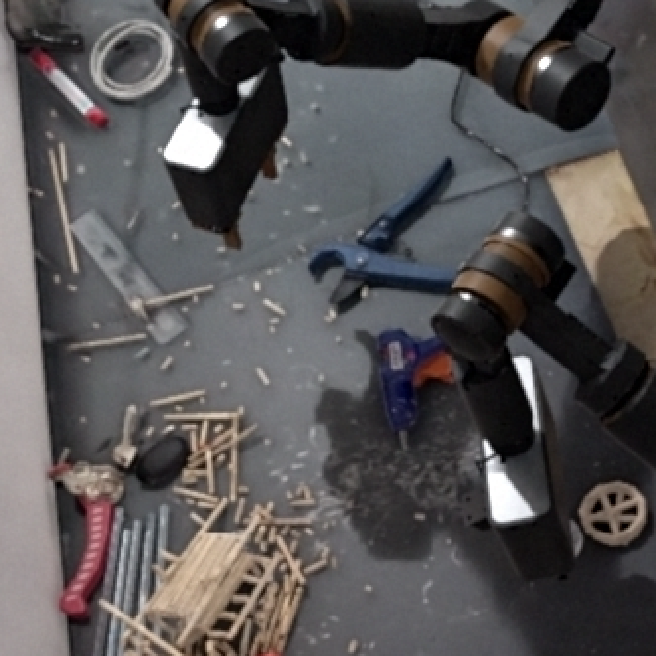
Prompt: Depth reading at the wooden stick structure at pixel (196, 609)?
Response: ~1.33 m

Prompt: The blue hot glue gun at pixel (402, 362) or the translucent flat strip at pixel (95, 238), which one's closer?
Response: The blue hot glue gun

Prompt: Camera distance of point (153, 449)?
Response: ~1.49 m

Prompt: How far is point (93, 463) to the translucent flat strip at pixel (95, 238)?
Response: ~0.28 m

Prompt: In this picture, how far from the camera is the blue cutting pliers at pixel (421, 275)?
Response: ~1.50 m

Prompt: Tell me the distance from the camera to point (566, 10).
Response: ~1.30 m

